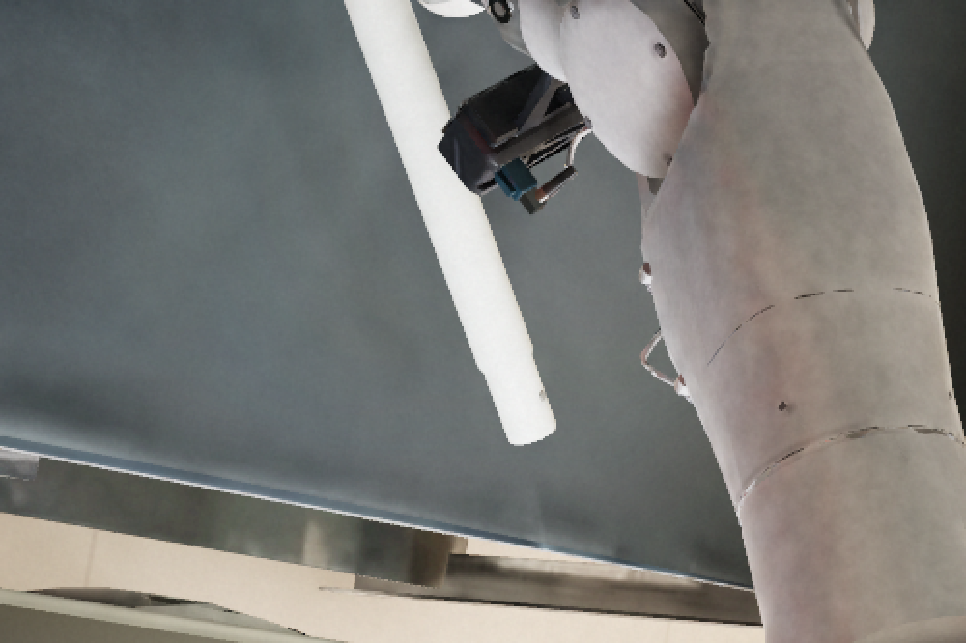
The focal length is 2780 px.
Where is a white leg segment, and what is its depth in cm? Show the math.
Pixel: (433, 180)
Edge pixels: (426, 225), (482, 205)
Apparent span = sqrt((482 - 426)^2 + (225 - 205)^2) = 59 px
Real span ≈ 2.7 cm
Distance = focal length * real span / apparent span = 2780 * 2.7 / 59 = 127.2 cm
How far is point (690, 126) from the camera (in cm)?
96.7
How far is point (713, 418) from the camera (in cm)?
95.3
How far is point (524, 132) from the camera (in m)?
1.17
